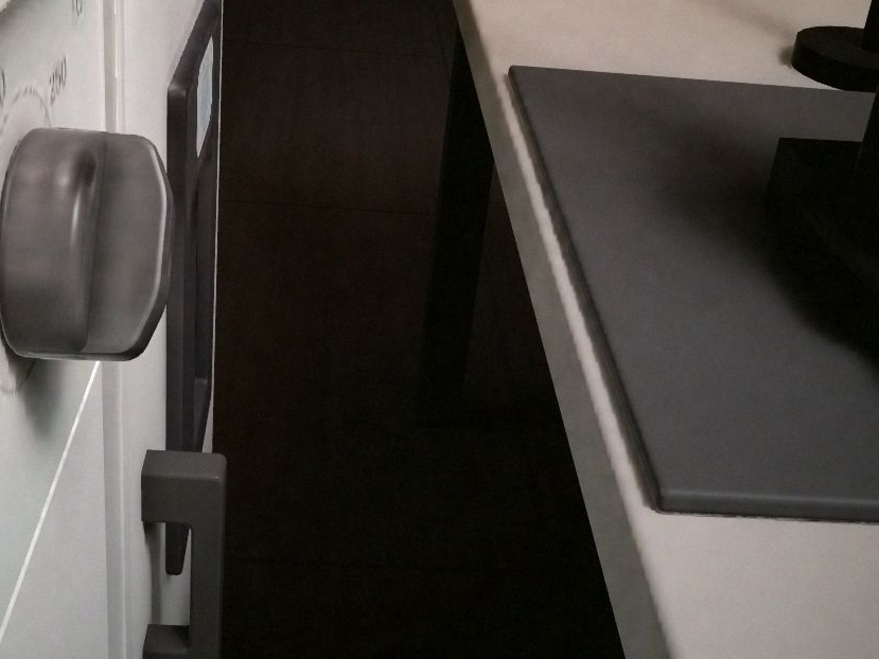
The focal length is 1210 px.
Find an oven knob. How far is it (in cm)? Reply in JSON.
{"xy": [76, 220], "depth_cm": 19.1}
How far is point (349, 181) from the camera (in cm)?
146.5
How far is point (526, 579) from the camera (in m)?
0.86
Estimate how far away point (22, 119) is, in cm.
20.3
